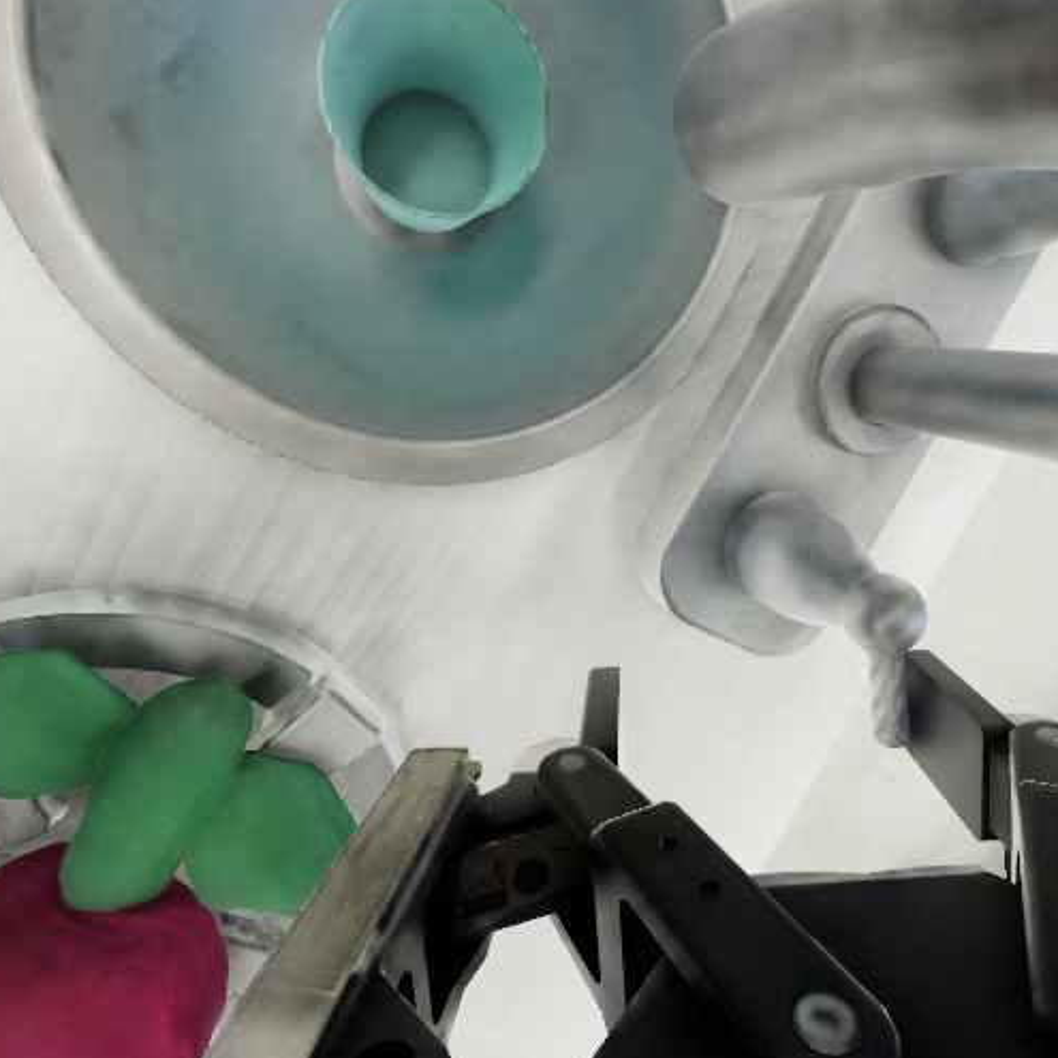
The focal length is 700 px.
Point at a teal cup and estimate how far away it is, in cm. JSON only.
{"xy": [467, 103], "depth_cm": 20.0}
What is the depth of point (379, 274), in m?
0.21
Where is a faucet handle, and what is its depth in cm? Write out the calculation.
Pixel: (830, 571)
Endpoints: (749, 504), (905, 674)
Size in the image = sqrt((905 - 749)^2 + (674 - 504)^2) = 231 px
Real size: about 5.4 cm
Depth = focal length * real size / size in the image = 700 * 5.4 / 231 = 16.4 cm
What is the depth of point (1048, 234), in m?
0.16
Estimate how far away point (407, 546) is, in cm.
17.2
